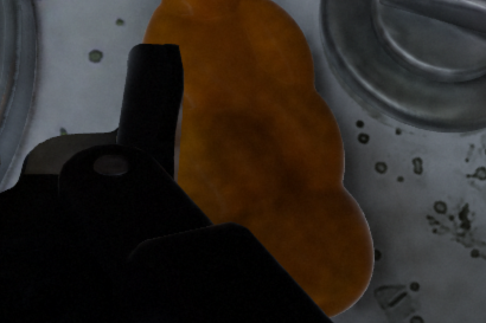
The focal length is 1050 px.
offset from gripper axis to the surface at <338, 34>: Right by 0.6 centimeters, down by 1.8 centimeters
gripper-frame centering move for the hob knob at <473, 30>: Right by 3.6 centimeters, down by 1.4 centimeters
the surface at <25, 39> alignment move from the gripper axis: Left by 6.4 centimeters, down by 1.6 centimeters
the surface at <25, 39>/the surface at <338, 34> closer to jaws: The surface at <338, 34>
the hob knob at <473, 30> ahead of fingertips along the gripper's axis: 6.0 centimeters
